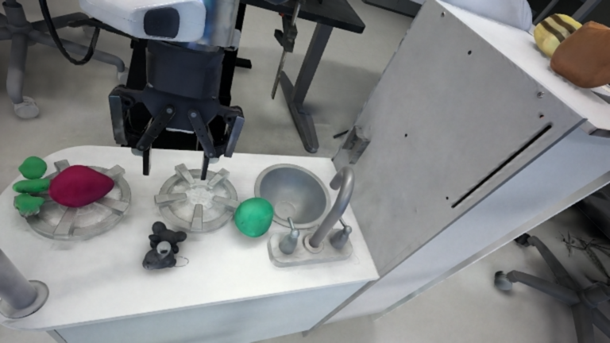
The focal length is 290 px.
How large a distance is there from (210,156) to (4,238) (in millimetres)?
298

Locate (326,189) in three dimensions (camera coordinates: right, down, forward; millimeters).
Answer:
(48, 39, 637)

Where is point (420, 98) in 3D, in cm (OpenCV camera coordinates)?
(18.2, -11.5, 45.9)

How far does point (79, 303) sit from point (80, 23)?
0.327 m

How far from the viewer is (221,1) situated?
26.0cm

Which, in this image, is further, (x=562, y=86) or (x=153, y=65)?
(x=562, y=86)

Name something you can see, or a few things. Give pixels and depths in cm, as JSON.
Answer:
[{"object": "grey tap", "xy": [346, 180], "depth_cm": 43.7}, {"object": "brown plush", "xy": [588, 67], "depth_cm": 34.2}, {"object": "grey chair", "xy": [575, 298], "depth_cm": 117.6}, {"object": "tap handle", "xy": [285, 243], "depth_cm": 47.5}, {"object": "office chair", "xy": [25, 34], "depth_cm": 107.7}, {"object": "small grey toy animal", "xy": [161, 258], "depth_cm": 40.6}]

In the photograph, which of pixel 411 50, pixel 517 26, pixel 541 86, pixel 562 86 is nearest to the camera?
pixel 541 86

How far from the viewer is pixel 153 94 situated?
12.27 inches

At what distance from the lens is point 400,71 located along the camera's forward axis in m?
0.501

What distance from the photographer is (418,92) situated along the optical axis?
46.3cm

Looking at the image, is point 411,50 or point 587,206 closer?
point 411,50

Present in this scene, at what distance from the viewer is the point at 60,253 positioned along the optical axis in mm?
394

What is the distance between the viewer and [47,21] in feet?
0.775

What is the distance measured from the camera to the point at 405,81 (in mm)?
490

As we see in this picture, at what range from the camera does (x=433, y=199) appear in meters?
0.431

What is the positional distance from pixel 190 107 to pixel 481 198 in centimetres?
37.1

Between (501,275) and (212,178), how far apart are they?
1.298m
